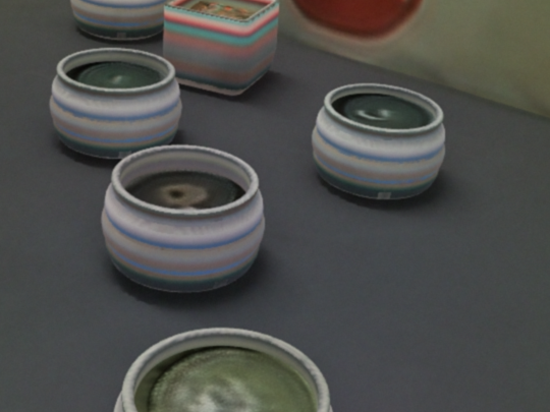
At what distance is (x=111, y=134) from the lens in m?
0.435

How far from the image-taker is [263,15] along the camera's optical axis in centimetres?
52.1

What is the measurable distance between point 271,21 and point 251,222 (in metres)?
0.213

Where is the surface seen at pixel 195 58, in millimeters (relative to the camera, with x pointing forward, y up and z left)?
(520, 83, 45)

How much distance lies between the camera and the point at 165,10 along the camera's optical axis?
51.6 centimetres

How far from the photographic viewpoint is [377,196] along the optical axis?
1.412 ft

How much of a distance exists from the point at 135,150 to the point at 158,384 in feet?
0.655

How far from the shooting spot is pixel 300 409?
10.17 inches

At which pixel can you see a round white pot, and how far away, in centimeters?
[89, 115], 43.3 centimeters

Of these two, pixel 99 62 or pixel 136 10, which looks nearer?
pixel 99 62

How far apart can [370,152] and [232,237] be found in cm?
10.0

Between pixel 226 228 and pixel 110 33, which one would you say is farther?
pixel 110 33

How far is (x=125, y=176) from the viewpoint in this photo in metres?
0.369

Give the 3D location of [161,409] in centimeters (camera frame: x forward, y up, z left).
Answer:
(25.4, -5.6, 3.1)

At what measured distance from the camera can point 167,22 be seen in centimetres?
51.8

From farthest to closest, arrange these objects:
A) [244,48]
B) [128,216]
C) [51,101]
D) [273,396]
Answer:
[244,48]
[51,101]
[128,216]
[273,396]

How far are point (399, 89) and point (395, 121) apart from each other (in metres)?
0.031

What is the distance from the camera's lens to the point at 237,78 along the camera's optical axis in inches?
20.41

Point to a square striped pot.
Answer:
(241,39)
